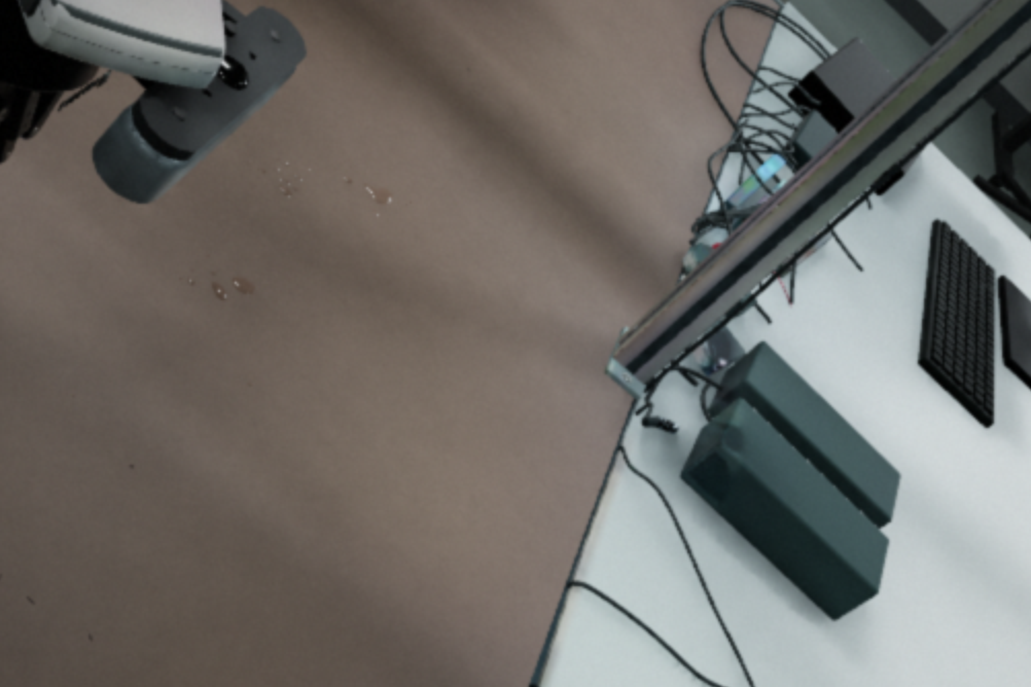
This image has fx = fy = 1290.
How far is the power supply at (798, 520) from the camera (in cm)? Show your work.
Physical size ≈ 21.3 cm
Endpoints: (702, 429), (876, 594)
Size in pixels = √((876 - 702)² + (594 - 429)²) = 240 px
Depth = focal length × physical size / size in pixels = 1290 × 21.3 / 240 = 114.5 cm
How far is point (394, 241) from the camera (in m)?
1.062
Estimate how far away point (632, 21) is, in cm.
163.4
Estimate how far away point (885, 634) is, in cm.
122.1
